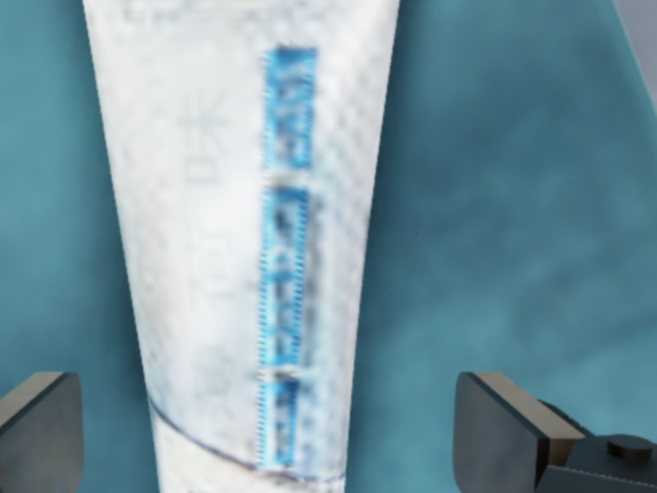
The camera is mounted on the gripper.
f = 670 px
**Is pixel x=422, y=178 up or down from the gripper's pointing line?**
up

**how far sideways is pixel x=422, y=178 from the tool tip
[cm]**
3.1 cm to the right

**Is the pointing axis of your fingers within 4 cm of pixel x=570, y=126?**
no

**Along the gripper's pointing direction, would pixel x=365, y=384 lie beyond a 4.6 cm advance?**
no

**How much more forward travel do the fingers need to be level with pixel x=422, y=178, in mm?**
16 mm

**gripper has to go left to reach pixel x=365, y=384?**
no

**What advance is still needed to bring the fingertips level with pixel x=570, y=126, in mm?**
13 mm

